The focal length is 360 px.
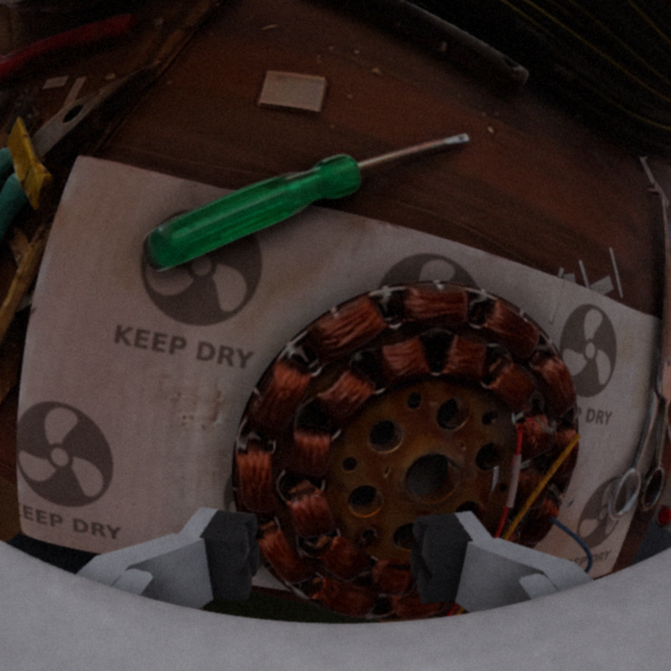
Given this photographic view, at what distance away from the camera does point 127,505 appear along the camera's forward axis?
0.363 feet

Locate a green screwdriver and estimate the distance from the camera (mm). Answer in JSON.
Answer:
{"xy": [239, 220], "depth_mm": 110}

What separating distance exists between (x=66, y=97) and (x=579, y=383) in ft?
0.92

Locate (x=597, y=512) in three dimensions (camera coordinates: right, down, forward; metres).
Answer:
(0.138, 0.093, 0.138)

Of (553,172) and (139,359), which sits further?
(553,172)

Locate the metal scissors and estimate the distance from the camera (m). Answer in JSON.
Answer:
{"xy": [666, 340], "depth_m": 0.135}

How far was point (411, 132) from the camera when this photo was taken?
0.430 ft

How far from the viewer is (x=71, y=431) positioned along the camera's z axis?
0.338 ft

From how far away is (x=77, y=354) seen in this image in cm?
10.4

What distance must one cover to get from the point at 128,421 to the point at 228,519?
0.204 ft

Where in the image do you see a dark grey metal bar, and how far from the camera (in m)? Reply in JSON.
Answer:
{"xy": [426, 23], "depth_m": 0.118}

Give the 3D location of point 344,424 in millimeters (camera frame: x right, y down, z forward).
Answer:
(3, 27, 109)

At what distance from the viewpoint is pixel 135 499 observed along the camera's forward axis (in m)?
0.11

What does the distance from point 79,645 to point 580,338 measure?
0.599 ft

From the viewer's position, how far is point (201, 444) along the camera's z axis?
0.12m

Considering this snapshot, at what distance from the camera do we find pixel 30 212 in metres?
0.11

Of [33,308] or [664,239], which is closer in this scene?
[33,308]

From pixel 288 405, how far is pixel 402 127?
11.8cm

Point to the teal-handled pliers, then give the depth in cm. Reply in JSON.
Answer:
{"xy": [23, 162], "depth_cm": 9.5}

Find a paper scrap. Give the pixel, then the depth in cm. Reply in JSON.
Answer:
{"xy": [291, 87], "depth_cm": 12.4}

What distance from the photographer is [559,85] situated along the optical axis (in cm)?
12.7

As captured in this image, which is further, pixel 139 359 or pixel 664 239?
pixel 664 239
